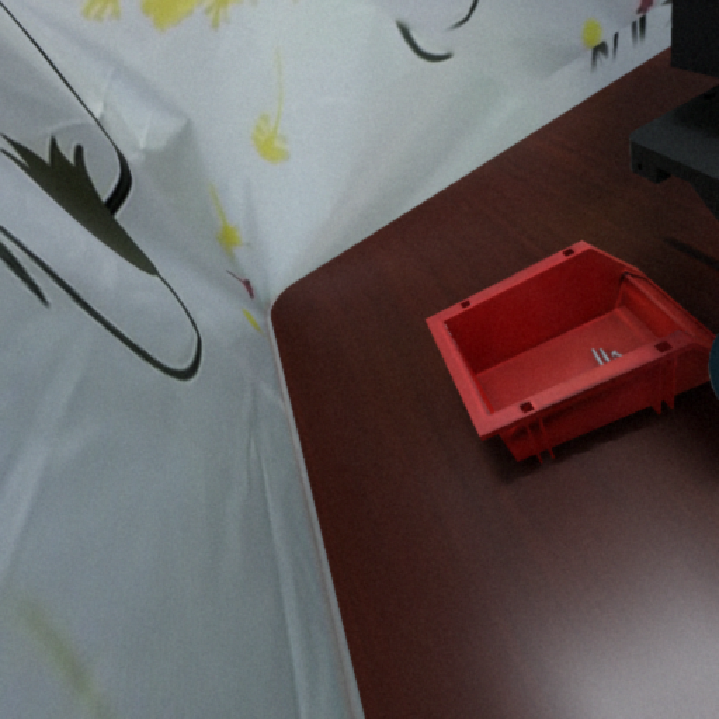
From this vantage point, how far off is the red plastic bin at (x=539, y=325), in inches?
13.6
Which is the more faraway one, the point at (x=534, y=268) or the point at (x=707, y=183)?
point at (x=534, y=268)
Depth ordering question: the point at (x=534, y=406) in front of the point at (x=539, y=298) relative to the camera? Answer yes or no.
Yes
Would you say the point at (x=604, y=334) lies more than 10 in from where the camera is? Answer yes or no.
Yes
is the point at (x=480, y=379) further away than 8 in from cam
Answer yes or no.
Yes
